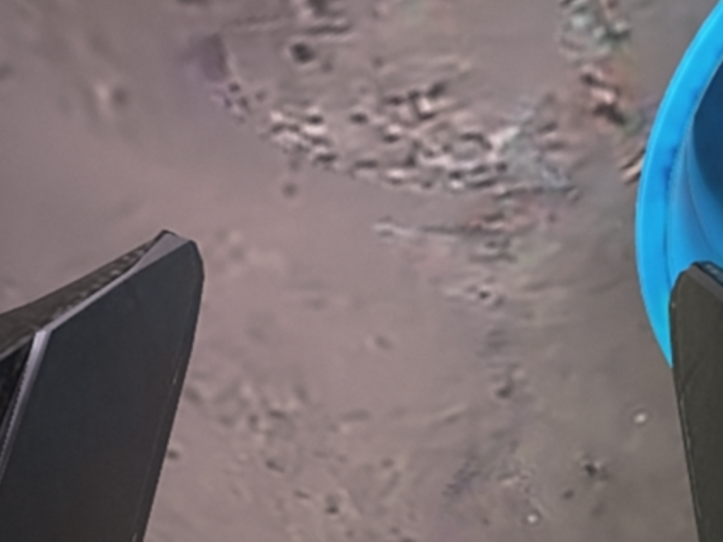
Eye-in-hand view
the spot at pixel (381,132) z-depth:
31 centimeters
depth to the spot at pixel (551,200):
32 centimeters
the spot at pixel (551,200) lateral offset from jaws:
4 centimeters right
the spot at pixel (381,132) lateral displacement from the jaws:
2 centimeters left
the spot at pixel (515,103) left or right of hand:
Right
